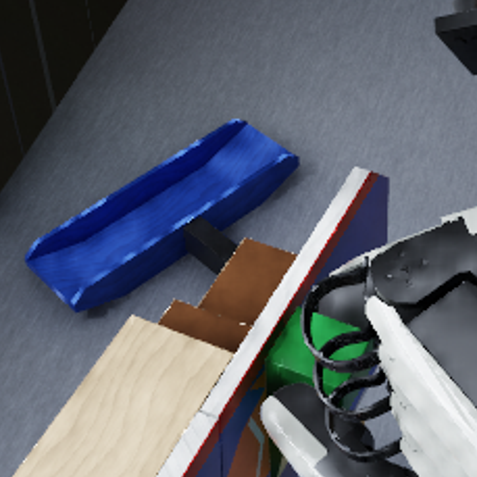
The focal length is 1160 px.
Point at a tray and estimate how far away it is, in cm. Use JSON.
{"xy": [215, 190], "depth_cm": 62.0}
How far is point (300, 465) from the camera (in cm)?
29.9
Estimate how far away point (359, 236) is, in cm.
37.8
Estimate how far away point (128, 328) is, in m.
0.331
